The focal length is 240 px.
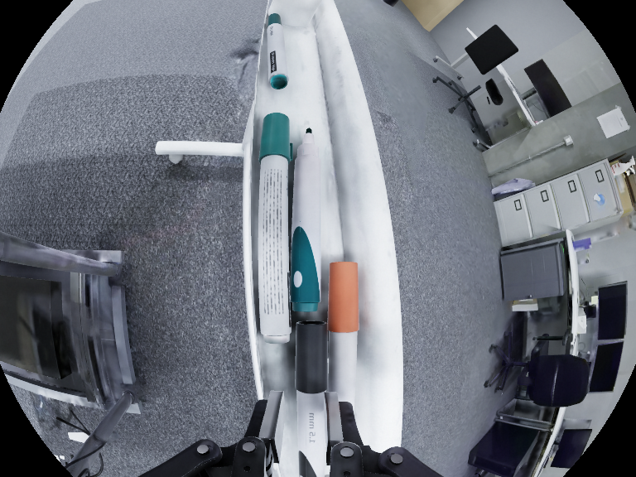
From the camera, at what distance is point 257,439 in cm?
6.8

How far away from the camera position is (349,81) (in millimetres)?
168

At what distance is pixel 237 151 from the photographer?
0.835 m

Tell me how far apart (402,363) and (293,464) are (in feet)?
0.353

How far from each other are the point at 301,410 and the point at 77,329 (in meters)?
0.928

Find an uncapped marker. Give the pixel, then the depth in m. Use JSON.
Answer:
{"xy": [310, 297], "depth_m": 0.125}

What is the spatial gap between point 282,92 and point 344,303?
167 mm

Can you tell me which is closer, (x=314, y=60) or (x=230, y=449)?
(x=230, y=449)

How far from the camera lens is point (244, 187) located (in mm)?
760

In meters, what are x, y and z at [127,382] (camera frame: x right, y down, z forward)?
(-0.662, 0.498, 0.515)

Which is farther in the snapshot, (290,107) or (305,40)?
(305,40)

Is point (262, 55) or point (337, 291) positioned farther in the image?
point (262, 55)

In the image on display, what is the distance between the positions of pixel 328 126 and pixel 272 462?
0.219m

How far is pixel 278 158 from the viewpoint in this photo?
0.133 metres

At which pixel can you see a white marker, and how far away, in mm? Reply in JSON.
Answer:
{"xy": [274, 279], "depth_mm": 119}

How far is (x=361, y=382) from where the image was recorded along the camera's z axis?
0.471 feet

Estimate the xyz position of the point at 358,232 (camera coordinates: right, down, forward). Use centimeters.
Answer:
(2.7, -0.4, 15.2)

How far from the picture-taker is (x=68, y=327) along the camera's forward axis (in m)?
0.472

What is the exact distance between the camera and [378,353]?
0.133 meters
